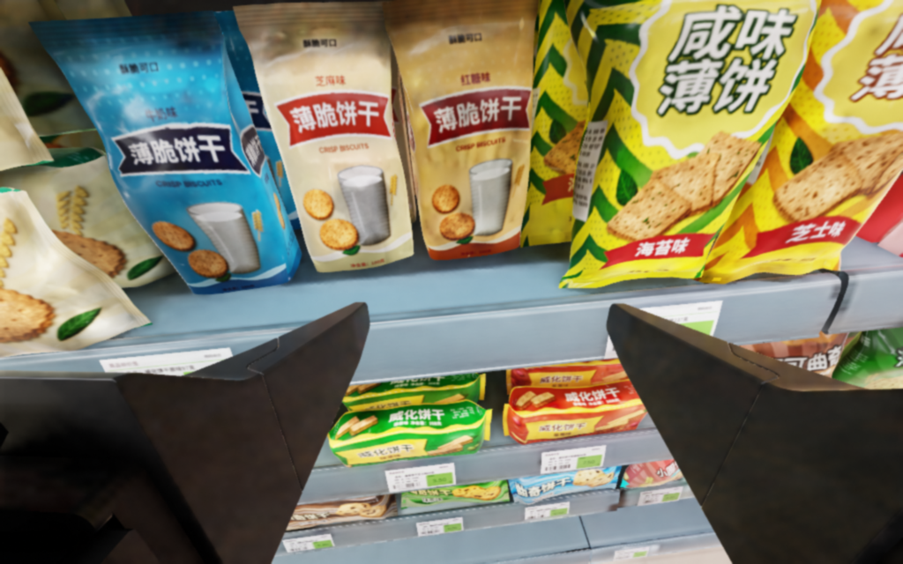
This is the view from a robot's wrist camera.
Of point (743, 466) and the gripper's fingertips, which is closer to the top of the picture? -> the gripper's fingertips
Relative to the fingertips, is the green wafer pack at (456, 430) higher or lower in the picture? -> lower
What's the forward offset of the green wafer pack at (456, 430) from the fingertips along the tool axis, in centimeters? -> 14.2 cm
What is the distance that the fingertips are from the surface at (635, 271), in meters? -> 0.142 m
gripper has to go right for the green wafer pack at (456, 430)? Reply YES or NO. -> NO
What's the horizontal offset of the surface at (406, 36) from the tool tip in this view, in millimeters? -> 46 mm left
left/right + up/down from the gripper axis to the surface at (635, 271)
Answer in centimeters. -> 10.5 cm right; 1.8 cm down
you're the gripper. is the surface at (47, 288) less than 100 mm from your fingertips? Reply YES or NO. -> NO
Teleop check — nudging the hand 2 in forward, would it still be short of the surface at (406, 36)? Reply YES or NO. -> YES
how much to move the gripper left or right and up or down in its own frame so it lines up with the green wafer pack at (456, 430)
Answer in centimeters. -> 1.4 cm left; 22.8 cm down
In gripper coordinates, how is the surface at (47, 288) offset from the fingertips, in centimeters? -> 24.4 cm left; 1.6 cm down; 4.7 cm forward
